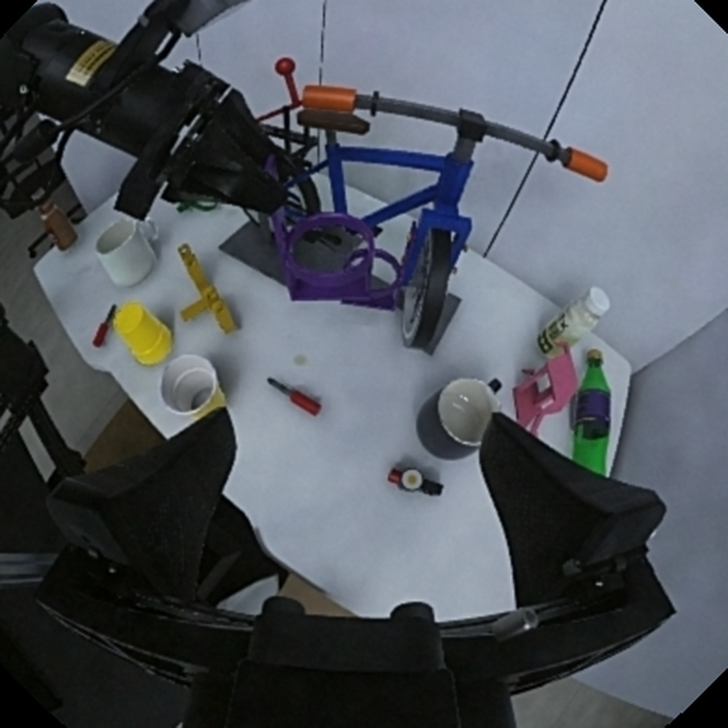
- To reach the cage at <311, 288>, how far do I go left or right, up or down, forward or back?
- Left by 50 mm / up by 11 mm / forward by 211 mm
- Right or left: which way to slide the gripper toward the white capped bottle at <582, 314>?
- Right
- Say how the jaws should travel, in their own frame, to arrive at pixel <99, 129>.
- Left by 140 mm / up by 143 mm / forward by 46 mm
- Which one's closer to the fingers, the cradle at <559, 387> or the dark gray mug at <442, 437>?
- The dark gray mug
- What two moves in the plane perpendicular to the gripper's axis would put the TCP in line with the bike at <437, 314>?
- Right by 77 mm / down by 20 mm
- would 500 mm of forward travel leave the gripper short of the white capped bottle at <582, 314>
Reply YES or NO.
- NO
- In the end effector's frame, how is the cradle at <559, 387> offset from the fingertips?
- Right by 244 mm / down by 105 mm / forward by 222 mm
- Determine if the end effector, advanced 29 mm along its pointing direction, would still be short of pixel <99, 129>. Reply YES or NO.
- YES
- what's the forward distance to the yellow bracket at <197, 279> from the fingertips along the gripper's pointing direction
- 366 mm
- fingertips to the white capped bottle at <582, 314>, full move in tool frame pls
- Right by 308 mm / down by 29 mm / forward by 290 mm
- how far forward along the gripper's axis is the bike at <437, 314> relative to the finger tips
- 231 mm
